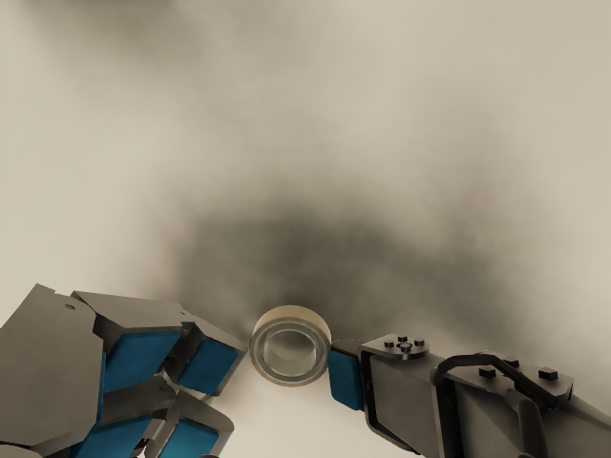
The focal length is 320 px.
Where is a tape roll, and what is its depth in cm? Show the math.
Pixel: (278, 320)
Edges: (285, 386), (294, 305)
Apparent span = √((294 − 285)² + (386 − 305)²) = 81 px
True span ≈ 4.2 cm
Distance from the camera = focal length × true span / apparent span = 320 × 4.2 / 81 = 16.6 cm
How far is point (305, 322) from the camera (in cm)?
15.3
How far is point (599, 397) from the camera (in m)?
0.185
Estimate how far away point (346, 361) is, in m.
0.137
